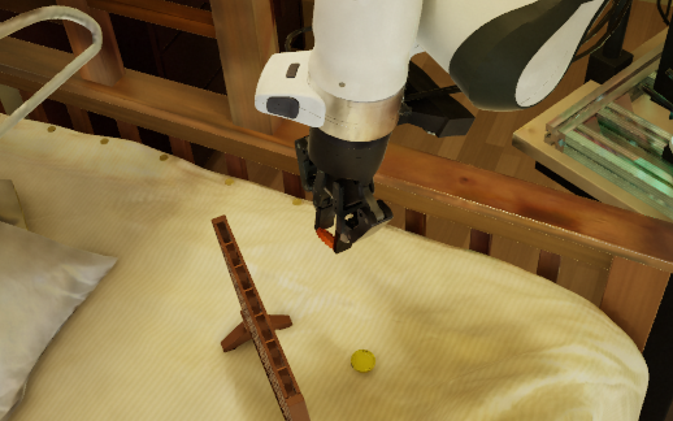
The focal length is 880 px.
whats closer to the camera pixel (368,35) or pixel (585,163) Pixel (368,35).
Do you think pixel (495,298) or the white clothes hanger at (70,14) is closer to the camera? The white clothes hanger at (70,14).
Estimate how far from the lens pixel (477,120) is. 264.2 cm.
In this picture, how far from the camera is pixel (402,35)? 71.5 cm.
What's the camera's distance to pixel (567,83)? 273.8 cm.
